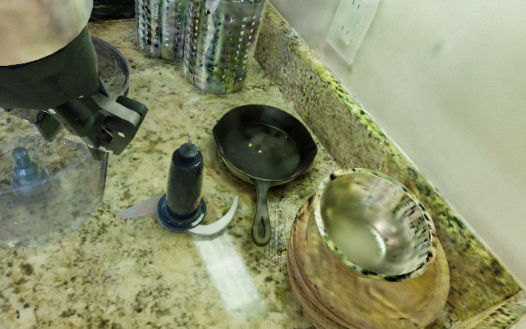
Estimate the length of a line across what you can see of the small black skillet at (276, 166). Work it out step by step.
True size ~ 12.7 cm
Edge pixels: (242, 179), (317, 151)
Apparent size = sqrt((317 - 242)**2 + (179 - 151)**2) = 80 px
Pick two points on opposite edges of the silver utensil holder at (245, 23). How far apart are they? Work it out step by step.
True size ~ 11.7 cm
Edge pixels: (184, 43), (255, 48)
Apparent size = sqrt((255 - 184)**2 + (48 - 43)**2) = 71 px
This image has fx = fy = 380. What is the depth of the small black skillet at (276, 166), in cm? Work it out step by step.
Distance = focal length * true size / apparent size = 380 * 12.7 / 80 = 60.3 cm
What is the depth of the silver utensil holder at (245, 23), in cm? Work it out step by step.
Distance = focal length * true size / apparent size = 380 * 11.7 / 71 = 62.6 cm
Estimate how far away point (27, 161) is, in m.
0.434
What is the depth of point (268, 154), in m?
0.604
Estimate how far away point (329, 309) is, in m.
0.395
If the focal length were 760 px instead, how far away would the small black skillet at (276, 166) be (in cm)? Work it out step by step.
Distance = focal length * true size / apparent size = 760 * 12.7 / 80 = 120.7 cm
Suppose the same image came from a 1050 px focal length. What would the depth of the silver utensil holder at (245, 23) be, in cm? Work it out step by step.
Distance = focal length * true size / apparent size = 1050 * 11.7 / 71 = 173.0 cm
